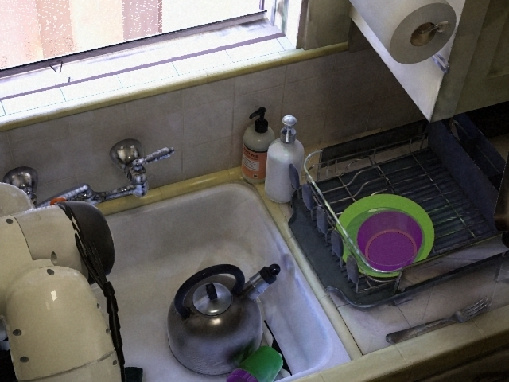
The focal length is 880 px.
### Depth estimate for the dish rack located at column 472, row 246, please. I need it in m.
Roughly 1.61 meters.

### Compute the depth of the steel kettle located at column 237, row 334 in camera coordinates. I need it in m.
Looks like 1.68 meters.

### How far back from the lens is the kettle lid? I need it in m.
Roughly 1.67 meters.

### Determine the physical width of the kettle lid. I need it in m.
Just about 0.08 meters.

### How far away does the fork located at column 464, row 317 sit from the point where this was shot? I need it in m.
The camera is 1.65 meters from the fork located at column 464, row 317.

